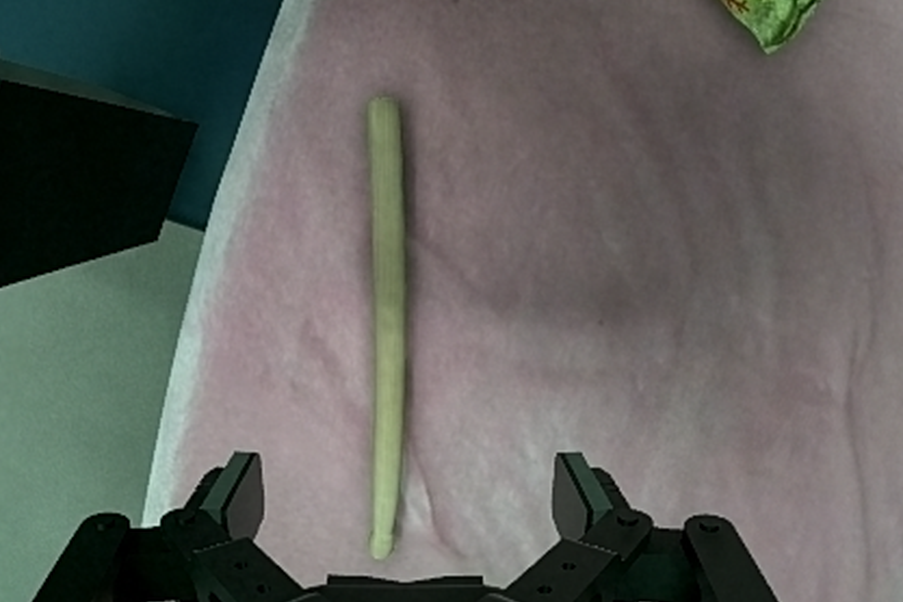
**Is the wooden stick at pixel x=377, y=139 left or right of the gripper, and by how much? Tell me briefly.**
Estimate: 15mm left.

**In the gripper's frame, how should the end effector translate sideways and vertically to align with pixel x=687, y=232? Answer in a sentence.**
The gripper should go 145mm right and 58mm up.

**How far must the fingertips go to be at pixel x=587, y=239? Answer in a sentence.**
That's about 178mm.

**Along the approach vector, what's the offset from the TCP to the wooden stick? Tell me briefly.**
About 127mm along the axis.

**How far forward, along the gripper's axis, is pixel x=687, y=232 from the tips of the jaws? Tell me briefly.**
About 144mm.

